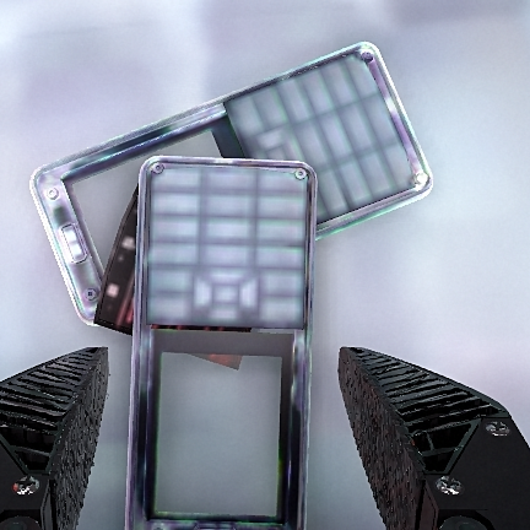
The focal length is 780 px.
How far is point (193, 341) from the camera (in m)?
0.25
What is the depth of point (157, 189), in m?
0.25
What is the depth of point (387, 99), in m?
0.26
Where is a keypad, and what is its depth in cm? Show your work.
Pixel: (344, 120)
Edges: (294, 75), (347, 213)
Size in pixels = √((347 − 294)² + (213 − 75)²) = 148 px
Physical size ≈ 5.0 cm
Depth = focal length × physical size ÷ size in pixels = 780 × 5.0 ÷ 148 = 26.4 cm
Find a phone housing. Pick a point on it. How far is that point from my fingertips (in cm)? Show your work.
Where the fingertips would meet: at (222, 349), depth ≈ 22.5 cm
Phone housing: at (205, 443), depth ≈ 24.6 cm
Ahead = object depth − fingertip depth = 24.6 − 22.5 = 2.1 cm
Right of the fingertips ≈ -0.5 cm
Down from the fingertips ≈ 3.2 cm
Total distance = √(ahead² + right² + down²) = √(2.1² + (-0.5)² + 3.2²) = 3.9 cm
